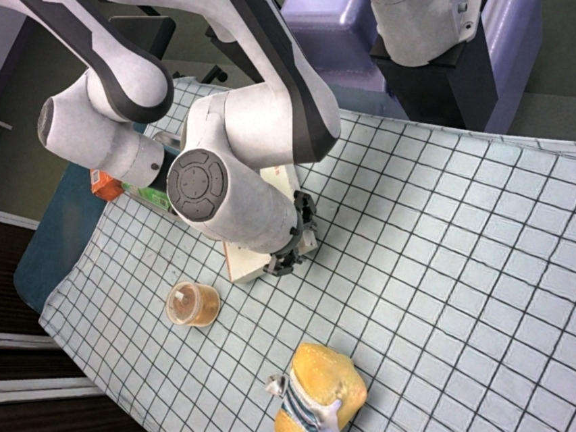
The clear round jar at <202, 318> or the yellow plush toy at <330, 399>, farther from camera?
1. the clear round jar
2. the yellow plush toy
-> 1.
Who's farther from the camera here, the spot at <541, 208> or the spot at <4, 362>?
1. the spot at <541, 208>
2. the spot at <4, 362>
-> 2.
Which one is deeper in the image, the spot at <71, 431> or the spot at <529, 208>?
1. the spot at <71, 431>
2. the spot at <529, 208>
-> 1.
Give me the depth of the spot at <468, 36>.
1. 68.8 centimeters
2. 41.5 centimeters
-> 1.
Checking: how far is the spot at <508, 82> from my camera right now?
1. 43.8 centimeters
2. 105.1 centimeters
3. 162.7 centimeters
4. 67.9 centimeters
-> 2.
Compute the norm of the vector from the clear round jar at <202, 318> to the spot at <468, 36>.
1. 38.7 centimeters
2. 68.3 centimeters
-> 2.
